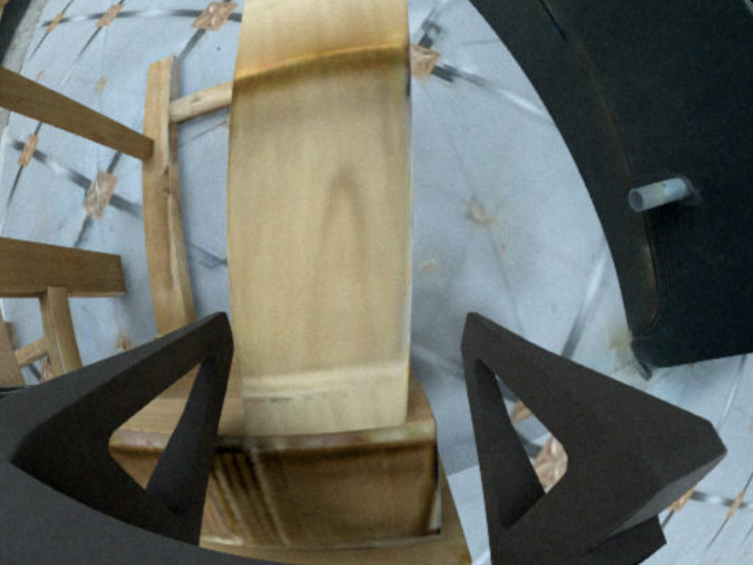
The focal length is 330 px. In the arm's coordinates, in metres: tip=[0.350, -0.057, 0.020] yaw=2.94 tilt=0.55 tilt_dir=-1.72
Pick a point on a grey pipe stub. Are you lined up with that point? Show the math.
Grey pipe stub: pixel (638, 201)
Spot straight below the gripper: (347, 326)
Offset right in the image ≈ 0.258 m
Offset up in the image ≈ 0.095 m
Image right, in the arm's axes = (cos(yaw), sin(yaw)) = (cos(2.94), sin(2.94)) = (-0.980, 0.200)
Image up, in the arm's axes = (-sin(yaw), cos(yaw)) = (-0.200, -0.980)
Move = offset right * image right + offset up * image up = 0.258 * (-0.980, 0.200) + 0.095 * (-0.200, -0.980) = (-0.272, -0.041) m
Goal = tip + move = (0.350, -0.057) + (-0.272, -0.041) = (0.078, -0.098) m
Length of the move = sqrt((-0.272)^2 + (-0.041)^2) = 0.275 m
Lined up (within 0.02 m)? 0.275 >= 0.02, so no
